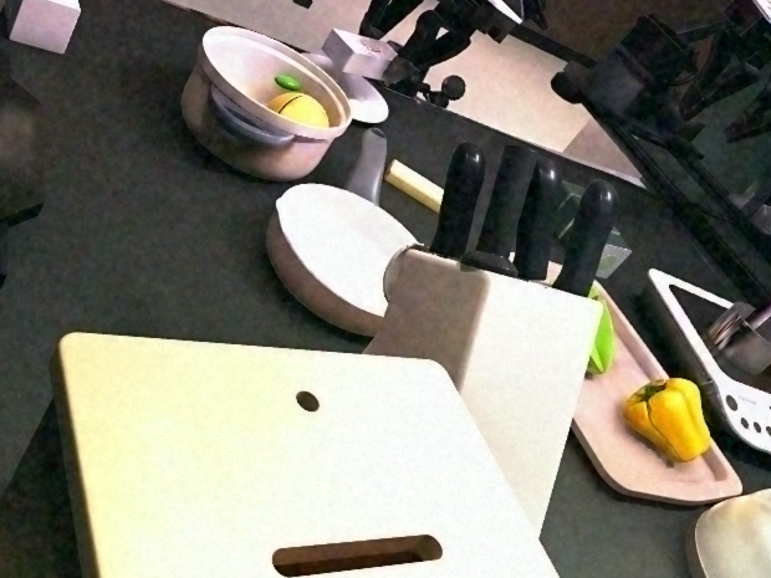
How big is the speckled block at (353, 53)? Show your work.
Actual size ≈ 5.9 cm
Edges: (323, 46), (389, 63)
Size in pixels = √((389 − 323)² + (63 − 46)²) = 68 px
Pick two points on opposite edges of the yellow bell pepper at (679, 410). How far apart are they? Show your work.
Actual size ≈ 4.7 cm
Edges: (650, 441), (699, 391)
Size in pixels = √((699 − 650)² + (441 − 391)²) = 70 px
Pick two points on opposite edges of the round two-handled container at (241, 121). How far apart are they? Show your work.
Actual size ≈ 10.4 cm
Edges: (194, 67), (328, 147)
Size in pixels = √((328 − 194)² + (147 − 67)²) = 156 px
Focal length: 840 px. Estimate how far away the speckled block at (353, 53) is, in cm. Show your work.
Distance = focal length × actual size / size in pixels = 840 × 5.9 / 68 = 72.9 cm
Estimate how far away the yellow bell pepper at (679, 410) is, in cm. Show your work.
Distance = focal length × actual size / size in pixels = 840 × 4.7 / 70 = 56.4 cm
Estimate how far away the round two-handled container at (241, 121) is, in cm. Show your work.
Distance = focal length × actual size / size in pixels = 840 × 10.4 / 156 = 56.0 cm
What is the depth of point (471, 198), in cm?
38.2
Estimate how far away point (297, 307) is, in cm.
49.3
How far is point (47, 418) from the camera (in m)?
0.246
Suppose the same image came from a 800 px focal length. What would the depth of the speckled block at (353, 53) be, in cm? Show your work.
Distance = focal length × actual size / size in pixels = 800 × 5.9 / 68 = 69.4 cm
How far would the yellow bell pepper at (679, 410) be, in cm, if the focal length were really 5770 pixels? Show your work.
Distance = focal length × actual size / size in pixels = 5770 × 4.7 / 70 = 387.4 cm
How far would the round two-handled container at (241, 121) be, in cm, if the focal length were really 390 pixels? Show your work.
Distance = focal length × actual size / size in pixels = 390 × 10.4 / 156 = 26.0 cm
